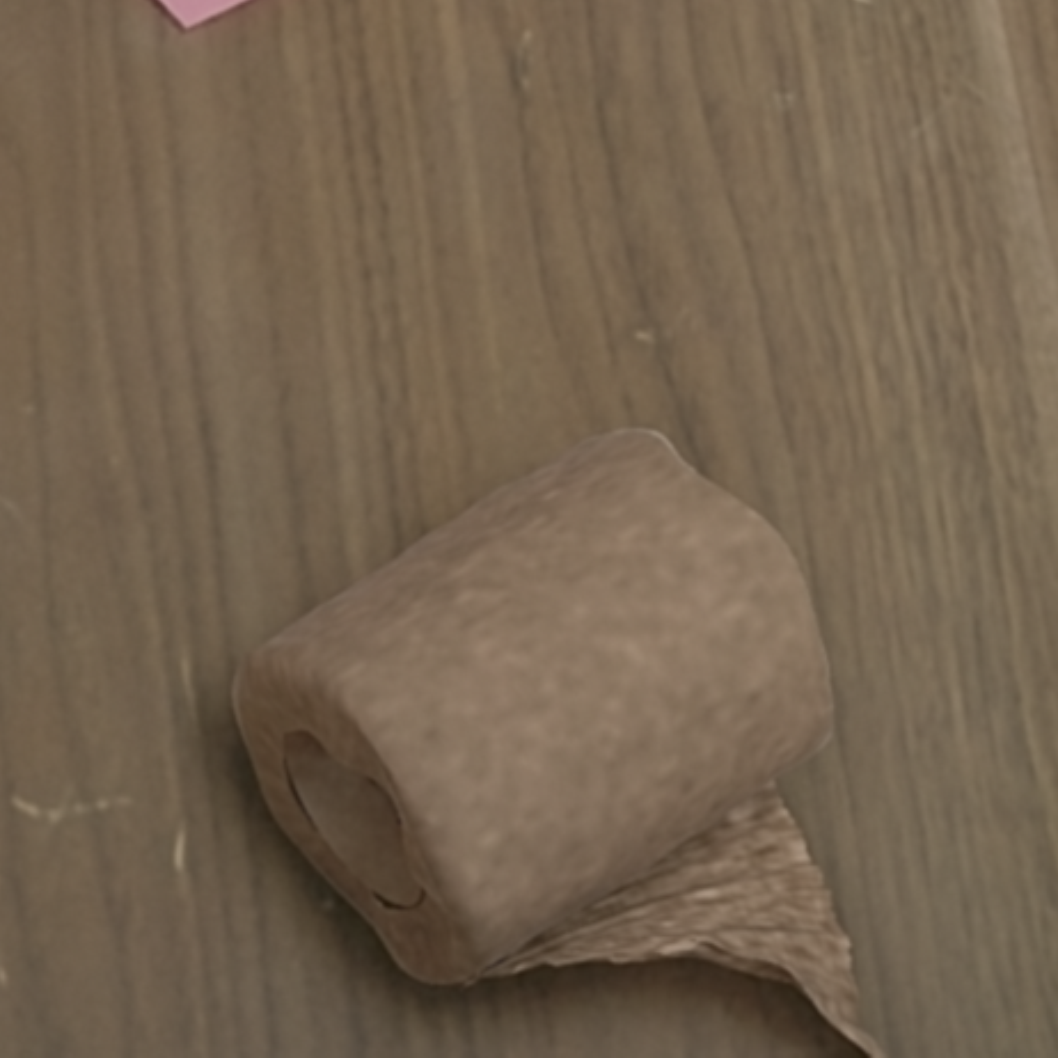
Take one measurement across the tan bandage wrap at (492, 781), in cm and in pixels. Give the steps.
Real span ≈ 9.2 cm
Endpoints: (272, 813), (830, 732)
Apparent span = √((830 − 272)² + (813 − 732)²) = 564 px
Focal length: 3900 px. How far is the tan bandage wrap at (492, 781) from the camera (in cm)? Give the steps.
Depth = focal length × real span / apparent span = 3900 × 9.2 / 564 = 63.6 cm
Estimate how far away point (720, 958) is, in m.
0.598
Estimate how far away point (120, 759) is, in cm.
64.6
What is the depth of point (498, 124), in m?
0.730
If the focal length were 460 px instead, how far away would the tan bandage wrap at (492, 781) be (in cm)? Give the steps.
Depth = focal length × real span / apparent span = 460 × 9.2 / 564 = 7.5 cm
